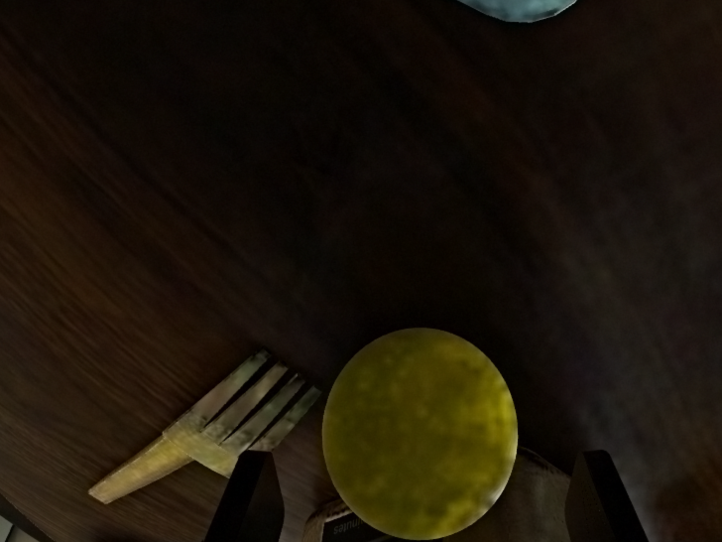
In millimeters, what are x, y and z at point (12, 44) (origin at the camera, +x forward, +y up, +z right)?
(96, 49, -81)

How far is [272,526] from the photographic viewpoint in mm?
106

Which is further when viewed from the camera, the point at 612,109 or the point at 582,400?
the point at 582,400

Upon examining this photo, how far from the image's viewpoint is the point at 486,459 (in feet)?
0.33

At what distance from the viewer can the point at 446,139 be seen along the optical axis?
0.10 m

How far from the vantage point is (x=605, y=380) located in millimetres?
139

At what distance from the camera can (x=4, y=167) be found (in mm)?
116

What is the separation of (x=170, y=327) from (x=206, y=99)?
0.222 ft

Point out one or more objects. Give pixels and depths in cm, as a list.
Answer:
- lemon [415,406]: 9.9 cm
- cream utensil [184,430]: 14.6 cm

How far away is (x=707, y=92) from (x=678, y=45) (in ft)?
0.04

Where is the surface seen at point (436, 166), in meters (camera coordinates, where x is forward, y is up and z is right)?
(0.105, 0.021, 0.015)

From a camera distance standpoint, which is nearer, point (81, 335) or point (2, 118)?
point (2, 118)

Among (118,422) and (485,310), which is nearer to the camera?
(485,310)

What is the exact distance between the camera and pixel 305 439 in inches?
6.55

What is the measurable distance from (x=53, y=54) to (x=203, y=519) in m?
0.20

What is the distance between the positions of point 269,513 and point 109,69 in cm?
9.8

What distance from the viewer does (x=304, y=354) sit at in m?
0.14

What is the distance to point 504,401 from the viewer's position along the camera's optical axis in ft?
0.35
